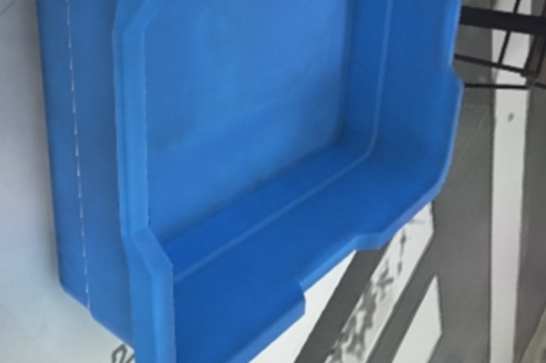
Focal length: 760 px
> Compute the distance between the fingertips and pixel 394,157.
17.2in away.
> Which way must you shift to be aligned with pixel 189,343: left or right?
Pretty sure it's left.
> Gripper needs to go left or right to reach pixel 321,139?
Right, I think.
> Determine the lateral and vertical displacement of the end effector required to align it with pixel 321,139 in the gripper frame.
Aligning the claw with pixel 321,139 in the tool frame takes 1.7in right and 4.4in down.
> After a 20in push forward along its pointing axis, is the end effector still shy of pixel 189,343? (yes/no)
no
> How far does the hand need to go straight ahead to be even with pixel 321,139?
16.0in or so.
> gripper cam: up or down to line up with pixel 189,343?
Down, in the camera frame.
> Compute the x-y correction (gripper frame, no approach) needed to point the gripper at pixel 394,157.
It's 3.7in right and 5.0in down in the gripper's frame.
